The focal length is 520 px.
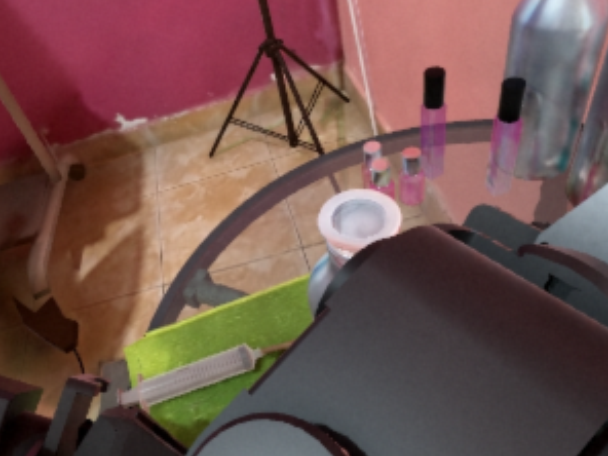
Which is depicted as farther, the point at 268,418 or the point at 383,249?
the point at 383,249

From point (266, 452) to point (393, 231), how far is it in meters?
0.145

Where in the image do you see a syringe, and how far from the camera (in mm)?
[171, 383], 421 mm

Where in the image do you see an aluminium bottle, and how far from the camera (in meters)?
(557, 21), 0.419 meters

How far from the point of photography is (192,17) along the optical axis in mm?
1599

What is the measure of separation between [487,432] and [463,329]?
2.1 centimetres

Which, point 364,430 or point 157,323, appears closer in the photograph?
point 364,430

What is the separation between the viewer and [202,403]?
1.404ft

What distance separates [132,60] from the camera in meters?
1.643

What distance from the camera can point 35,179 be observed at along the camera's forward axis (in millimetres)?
1794

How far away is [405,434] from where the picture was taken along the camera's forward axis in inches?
4.59

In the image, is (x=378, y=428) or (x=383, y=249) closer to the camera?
(x=378, y=428)

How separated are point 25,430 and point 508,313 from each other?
0.205 metres

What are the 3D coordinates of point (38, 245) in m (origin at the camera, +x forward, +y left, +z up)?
(1.520, 0.841, -0.057)

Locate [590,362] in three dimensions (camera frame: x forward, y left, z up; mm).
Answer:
(117, -56, -27)

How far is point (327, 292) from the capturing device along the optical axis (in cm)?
15.1

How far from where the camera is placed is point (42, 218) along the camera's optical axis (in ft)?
5.254

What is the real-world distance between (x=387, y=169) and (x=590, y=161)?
0.518ft

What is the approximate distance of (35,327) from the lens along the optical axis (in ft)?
4.494
